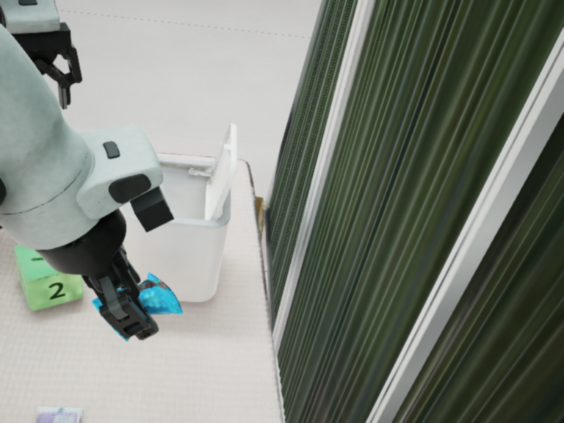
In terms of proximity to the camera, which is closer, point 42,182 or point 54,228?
point 42,182

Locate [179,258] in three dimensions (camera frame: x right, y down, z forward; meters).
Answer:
(-0.140, 0.064, 0.791)

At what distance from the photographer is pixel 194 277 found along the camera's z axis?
2.691 feet

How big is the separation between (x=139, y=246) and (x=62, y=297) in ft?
0.47

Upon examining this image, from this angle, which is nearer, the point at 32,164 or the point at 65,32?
the point at 32,164

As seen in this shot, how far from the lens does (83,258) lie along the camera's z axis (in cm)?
47.0

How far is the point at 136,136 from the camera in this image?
47.2cm

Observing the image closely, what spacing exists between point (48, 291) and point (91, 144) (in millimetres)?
402

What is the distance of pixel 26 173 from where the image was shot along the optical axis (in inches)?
15.44

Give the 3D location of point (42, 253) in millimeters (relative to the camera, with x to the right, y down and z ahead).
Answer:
(-194, 34, 467)

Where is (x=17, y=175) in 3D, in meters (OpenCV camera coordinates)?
(-0.178, -0.024, 0.388)

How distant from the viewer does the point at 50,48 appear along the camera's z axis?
756 millimetres

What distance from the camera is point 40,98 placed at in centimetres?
38.1

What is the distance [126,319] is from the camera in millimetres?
501

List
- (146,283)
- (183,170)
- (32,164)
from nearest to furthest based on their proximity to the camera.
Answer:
1. (32,164)
2. (146,283)
3. (183,170)

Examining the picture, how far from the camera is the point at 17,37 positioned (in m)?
0.73

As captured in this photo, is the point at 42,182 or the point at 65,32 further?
the point at 65,32

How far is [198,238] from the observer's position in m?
0.77

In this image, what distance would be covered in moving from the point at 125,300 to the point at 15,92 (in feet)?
0.65

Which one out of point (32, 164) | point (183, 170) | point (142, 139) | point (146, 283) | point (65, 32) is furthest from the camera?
point (183, 170)

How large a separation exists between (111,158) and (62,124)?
1.94 inches

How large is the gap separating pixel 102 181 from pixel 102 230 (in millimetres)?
54

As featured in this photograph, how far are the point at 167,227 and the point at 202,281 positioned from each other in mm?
116
